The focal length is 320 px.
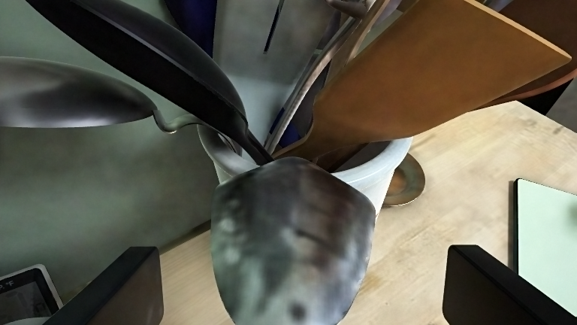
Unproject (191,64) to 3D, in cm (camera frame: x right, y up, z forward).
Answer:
(-3.4, 3.5, 11.4)

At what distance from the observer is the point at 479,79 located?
120mm

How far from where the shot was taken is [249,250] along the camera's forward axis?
8.7cm

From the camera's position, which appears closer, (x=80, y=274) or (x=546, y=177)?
(x=80, y=274)

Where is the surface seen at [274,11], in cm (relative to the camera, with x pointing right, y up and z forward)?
(-0.7, 8.0, 16.8)

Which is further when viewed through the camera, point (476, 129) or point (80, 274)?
point (476, 129)

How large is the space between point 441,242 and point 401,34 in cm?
29.8

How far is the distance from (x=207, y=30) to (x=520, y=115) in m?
0.48

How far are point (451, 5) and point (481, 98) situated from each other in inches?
2.17

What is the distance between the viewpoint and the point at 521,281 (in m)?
0.07

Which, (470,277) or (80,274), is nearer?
(470,277)

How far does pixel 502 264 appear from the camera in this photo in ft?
0.24

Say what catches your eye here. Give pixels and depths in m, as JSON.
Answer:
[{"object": "steel ladle", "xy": [85, 90], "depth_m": 0.138}, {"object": "wooden turner", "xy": [415, 89], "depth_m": 0.130}, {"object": "black spoon", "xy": [178, 56], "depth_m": 0.109}]

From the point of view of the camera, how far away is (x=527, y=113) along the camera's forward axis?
482 millimetres

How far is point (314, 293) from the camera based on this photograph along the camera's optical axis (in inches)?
3.02

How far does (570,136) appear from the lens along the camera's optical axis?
448 millimetres

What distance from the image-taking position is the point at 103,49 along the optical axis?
142 millimetres

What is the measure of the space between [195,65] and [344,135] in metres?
0.09
